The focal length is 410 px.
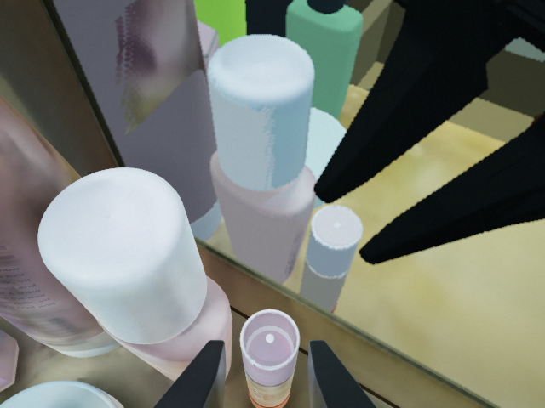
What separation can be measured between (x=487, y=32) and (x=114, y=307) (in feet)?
0.25

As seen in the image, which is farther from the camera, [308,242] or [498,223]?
[308,242]

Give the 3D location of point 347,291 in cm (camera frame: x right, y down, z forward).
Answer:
(2.0, 2.4, 11.2)

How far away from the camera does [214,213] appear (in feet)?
0.40

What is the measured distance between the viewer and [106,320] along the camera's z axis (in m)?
0.09

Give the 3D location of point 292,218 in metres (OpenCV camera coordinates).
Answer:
(0.005, 0.003, 0.098)

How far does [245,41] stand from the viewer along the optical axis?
0.07 m

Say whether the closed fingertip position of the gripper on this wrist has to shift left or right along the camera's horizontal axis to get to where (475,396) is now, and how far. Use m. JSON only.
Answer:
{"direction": "right", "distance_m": 0.059}

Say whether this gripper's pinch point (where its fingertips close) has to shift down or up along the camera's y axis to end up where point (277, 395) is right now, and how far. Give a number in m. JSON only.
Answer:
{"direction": "down", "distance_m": 0.022}

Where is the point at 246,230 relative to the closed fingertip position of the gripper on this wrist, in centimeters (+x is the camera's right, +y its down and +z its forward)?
(-0.6, -3.3, 0.6)

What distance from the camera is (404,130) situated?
0.203 feet

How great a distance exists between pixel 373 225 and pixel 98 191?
0.06 m

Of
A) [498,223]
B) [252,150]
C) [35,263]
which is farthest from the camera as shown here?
[35,263]

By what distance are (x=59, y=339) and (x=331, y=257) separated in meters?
0.11

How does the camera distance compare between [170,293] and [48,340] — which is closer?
[170,293]

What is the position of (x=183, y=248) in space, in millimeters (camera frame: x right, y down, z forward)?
(-18, 9, 82)

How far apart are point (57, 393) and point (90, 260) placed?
4.00 inches

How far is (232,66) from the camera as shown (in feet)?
0.23

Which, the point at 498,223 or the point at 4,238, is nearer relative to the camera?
the point at 498,223

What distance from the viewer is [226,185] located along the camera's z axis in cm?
10.4

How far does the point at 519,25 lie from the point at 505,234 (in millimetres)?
35

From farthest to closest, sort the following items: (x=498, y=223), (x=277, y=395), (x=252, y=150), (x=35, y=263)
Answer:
1. (x=277, y=395)
2. (x=35, y=263)
3. (x=252, y=150)
4. (x=498, y=223)

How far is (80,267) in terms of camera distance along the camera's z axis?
7.3 centimetres

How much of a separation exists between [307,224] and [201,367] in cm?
4.1

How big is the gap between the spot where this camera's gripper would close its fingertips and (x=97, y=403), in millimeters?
74

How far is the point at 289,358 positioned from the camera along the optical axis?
0.11 metres

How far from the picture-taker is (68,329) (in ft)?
0.47
